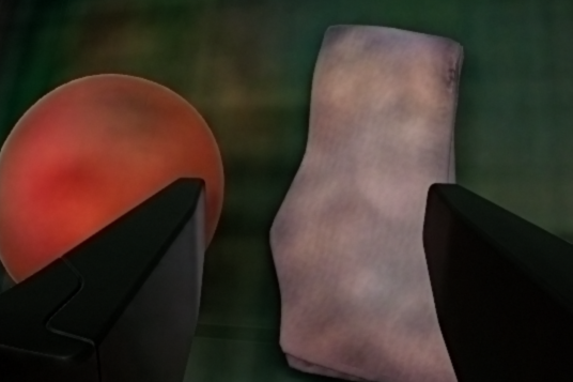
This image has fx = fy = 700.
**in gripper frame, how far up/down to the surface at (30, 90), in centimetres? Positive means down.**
3.9

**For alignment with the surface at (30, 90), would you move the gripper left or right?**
left

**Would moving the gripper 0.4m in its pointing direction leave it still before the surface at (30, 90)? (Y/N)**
N

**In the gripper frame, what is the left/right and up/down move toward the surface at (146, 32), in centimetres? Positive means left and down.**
[5.4, 1.5]

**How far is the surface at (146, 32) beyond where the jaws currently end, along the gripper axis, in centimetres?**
16.4

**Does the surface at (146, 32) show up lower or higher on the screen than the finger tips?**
higher

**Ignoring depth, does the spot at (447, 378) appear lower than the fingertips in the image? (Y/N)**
Y

